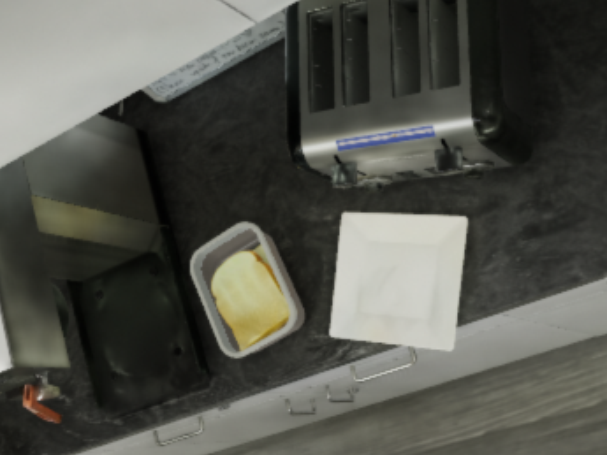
Measured across, the white plate at (386, 269) comes to 0.18 m.
The estimated distance from the silver toaster at (435, 90) to the coffee maker at (106, 201) is 0.52 m.
